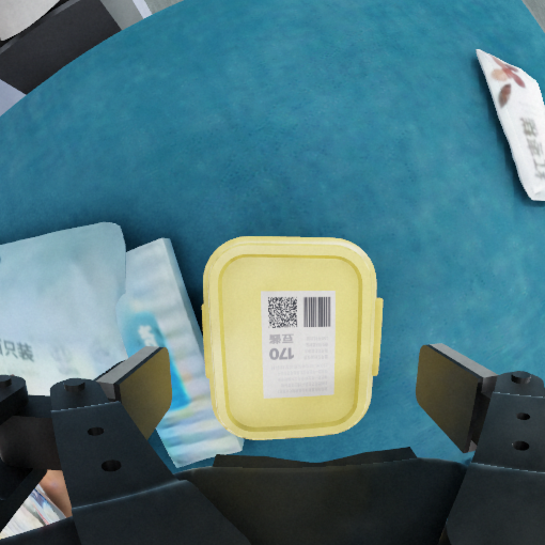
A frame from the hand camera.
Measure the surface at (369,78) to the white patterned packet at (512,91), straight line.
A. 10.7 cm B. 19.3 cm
A.
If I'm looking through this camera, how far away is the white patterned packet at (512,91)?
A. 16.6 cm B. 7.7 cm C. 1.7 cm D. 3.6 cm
A.
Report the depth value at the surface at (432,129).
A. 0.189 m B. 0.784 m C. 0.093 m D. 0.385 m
A.
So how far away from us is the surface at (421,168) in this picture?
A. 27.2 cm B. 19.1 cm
B.
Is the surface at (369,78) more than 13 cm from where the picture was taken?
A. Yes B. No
A.
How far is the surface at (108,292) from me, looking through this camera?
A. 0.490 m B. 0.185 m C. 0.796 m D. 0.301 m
B.
